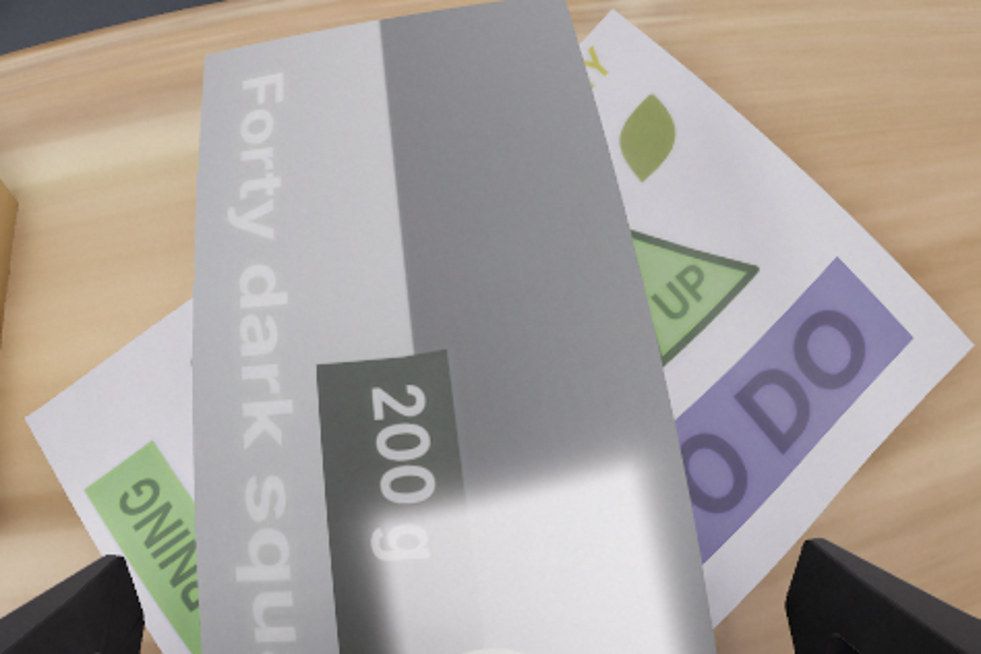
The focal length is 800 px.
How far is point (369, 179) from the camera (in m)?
0.118
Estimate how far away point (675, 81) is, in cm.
19.9
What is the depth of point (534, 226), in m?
0.113
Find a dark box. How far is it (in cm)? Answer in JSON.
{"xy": [398, 555], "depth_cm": 9.5}
